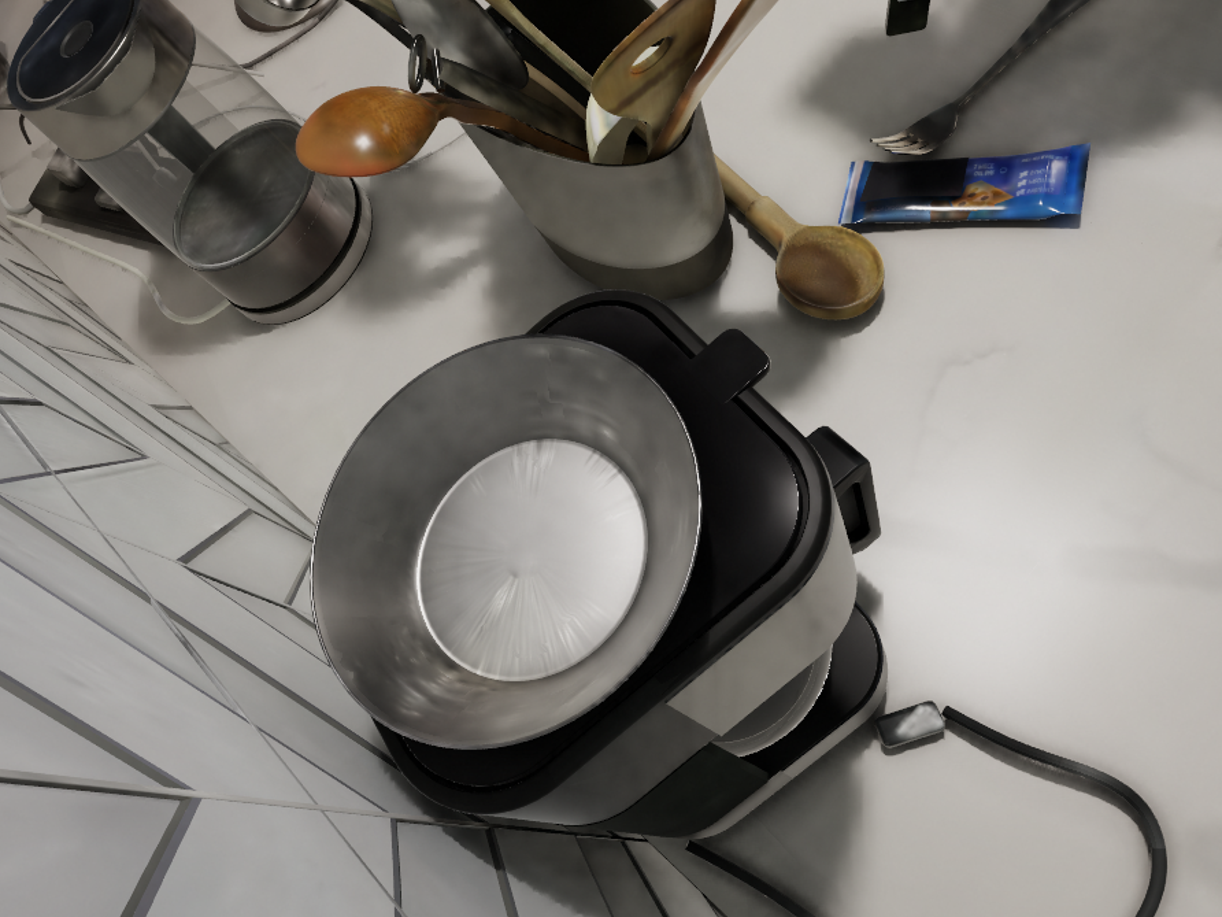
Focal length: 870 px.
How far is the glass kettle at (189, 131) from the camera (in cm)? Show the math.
Physical span ≈ 13.8 cm
Endpoints: (120, 206), (246, 71)
Span in the image = sqrt((246 - 120)^2 + (206 - 71)^2) = 185 px
Distance from the camera = focal length * physical span / span in the image = 870 * 13.8 / 185 = 64.9 cm
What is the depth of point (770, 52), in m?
0.65
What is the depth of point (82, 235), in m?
0.95
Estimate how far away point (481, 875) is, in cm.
28.6
